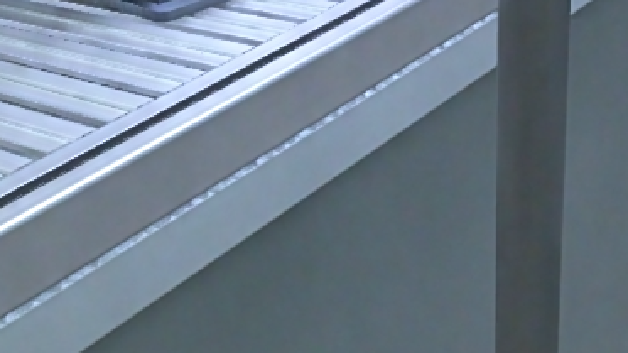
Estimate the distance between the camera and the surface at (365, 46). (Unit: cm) approx. 68.9 cm
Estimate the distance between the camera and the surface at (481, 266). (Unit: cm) approx. 91.3 cm
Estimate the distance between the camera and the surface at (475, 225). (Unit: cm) approx. 89.0 cm
